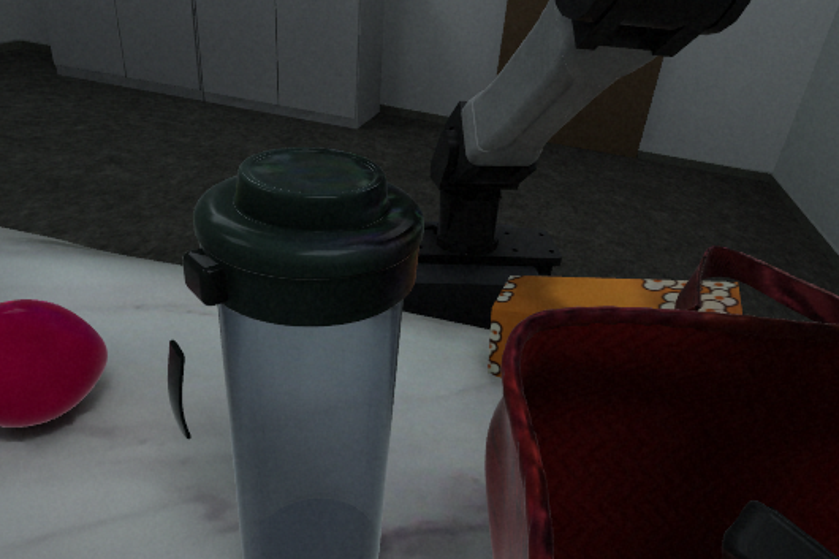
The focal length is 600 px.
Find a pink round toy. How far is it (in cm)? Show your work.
Location: (41, 380)
Edge pixels: (39, 301), (39, 424)
Span in the image = 424 - 301 = 123 px
Real span: about 7.0 cm
Depth = focal length * real span / span in the image = 600 * 7.0 / 123 = 34.1 cm
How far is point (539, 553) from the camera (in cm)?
13.3
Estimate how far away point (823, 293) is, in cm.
30.9
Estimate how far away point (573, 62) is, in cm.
35.9
